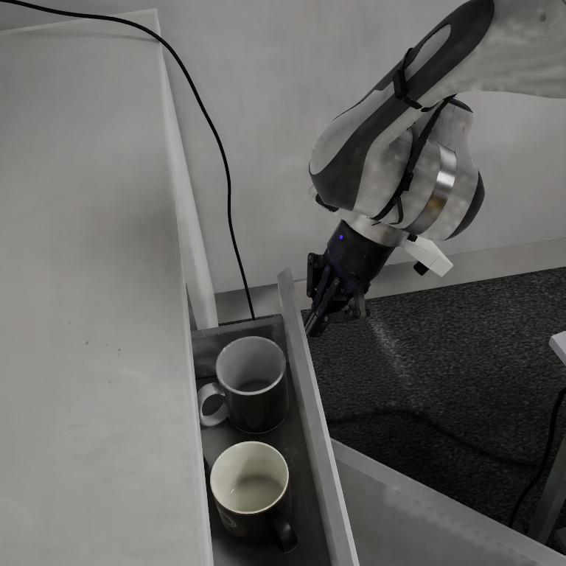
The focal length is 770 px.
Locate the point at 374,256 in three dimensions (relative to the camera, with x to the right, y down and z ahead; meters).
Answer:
(0.109, -0.032, 0.914)

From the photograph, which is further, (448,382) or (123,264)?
(448,382)

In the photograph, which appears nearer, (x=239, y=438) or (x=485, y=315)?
(x=239, y=438)

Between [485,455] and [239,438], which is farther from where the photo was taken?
[485,455]

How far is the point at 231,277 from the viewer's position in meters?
1.92

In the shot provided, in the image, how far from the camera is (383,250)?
0.91m

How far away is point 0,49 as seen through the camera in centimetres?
132.3

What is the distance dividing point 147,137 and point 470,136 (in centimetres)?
84.4

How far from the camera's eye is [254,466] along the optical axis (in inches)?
37.22

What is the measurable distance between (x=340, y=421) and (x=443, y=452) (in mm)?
246

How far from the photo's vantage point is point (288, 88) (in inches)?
60.44

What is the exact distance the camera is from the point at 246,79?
150.5 cm

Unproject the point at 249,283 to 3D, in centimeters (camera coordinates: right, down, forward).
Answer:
(-8.5, 0.1, 194.6)

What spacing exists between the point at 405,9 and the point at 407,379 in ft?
2.86

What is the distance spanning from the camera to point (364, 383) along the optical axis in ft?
6.18

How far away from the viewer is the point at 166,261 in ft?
3.16

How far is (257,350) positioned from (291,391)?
0.289 ft
